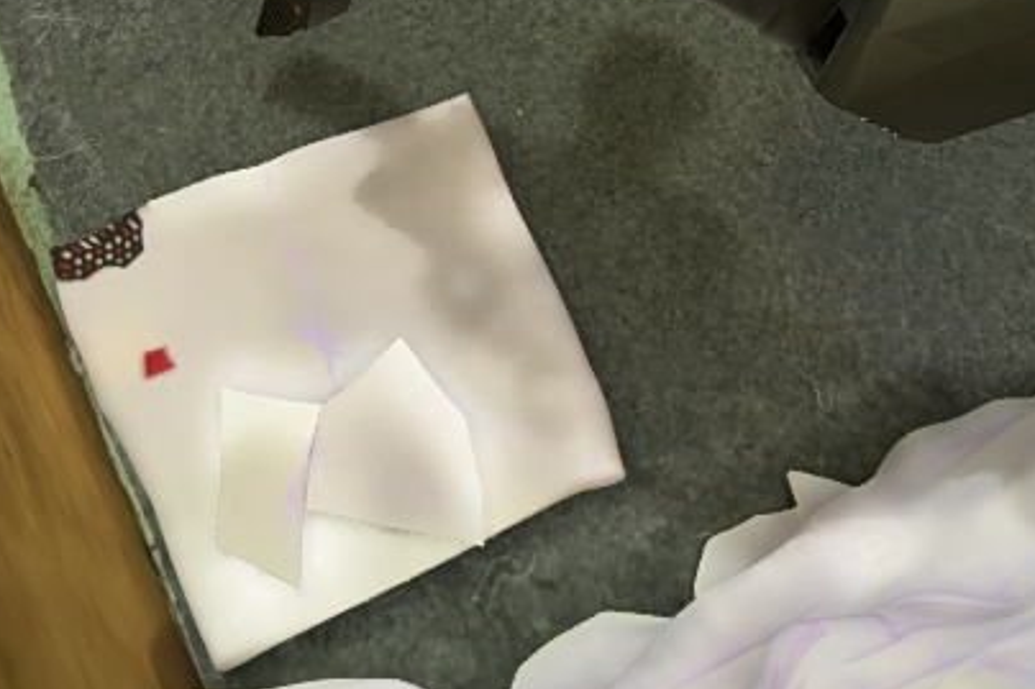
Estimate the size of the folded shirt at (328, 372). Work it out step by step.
True size ≈ 23.1 cm
Edges: (130, 461), (550, 274)
Apparent size = √((550 − 130)² + (461 − 274)²) = 460 px
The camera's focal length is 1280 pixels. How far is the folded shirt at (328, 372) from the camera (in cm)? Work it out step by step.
Depth = focal length × true size ÷ apparent size = 1280 × 23.1 ÷ 460 = 64.3 cm
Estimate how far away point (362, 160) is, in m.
0.71
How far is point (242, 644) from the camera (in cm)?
60.1
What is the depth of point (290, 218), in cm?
69.8
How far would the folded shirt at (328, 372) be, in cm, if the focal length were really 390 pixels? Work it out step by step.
Depth = focal length × true size ÷ apparent size = 390 × 23.1 ÷ 460 = 19.6 cm
